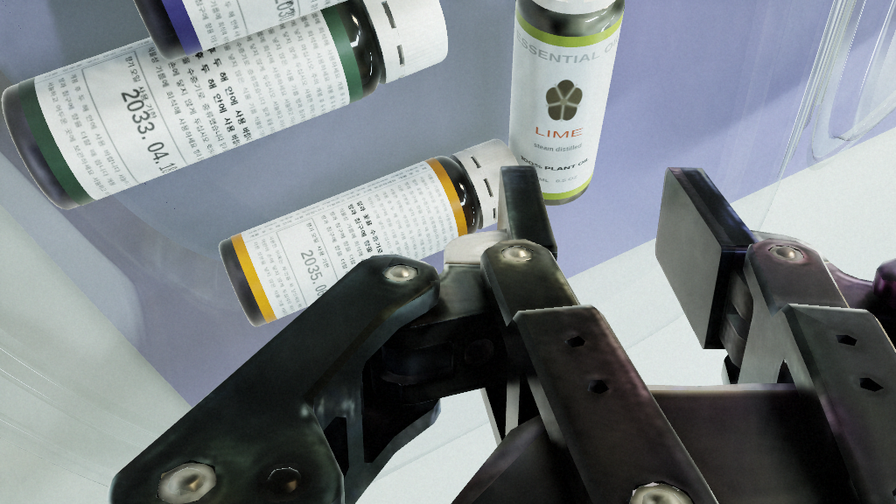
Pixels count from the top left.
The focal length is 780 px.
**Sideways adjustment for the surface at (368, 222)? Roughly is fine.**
left: 5 centimeters

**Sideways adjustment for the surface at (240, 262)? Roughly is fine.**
left: 8 centimeters

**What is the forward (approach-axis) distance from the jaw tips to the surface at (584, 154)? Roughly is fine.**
3 centimeters

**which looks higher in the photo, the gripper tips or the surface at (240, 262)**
the gripper tips

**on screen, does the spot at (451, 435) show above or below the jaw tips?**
below

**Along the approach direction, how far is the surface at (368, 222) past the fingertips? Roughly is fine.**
2 centimeters

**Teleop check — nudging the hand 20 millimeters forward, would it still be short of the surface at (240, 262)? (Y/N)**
N

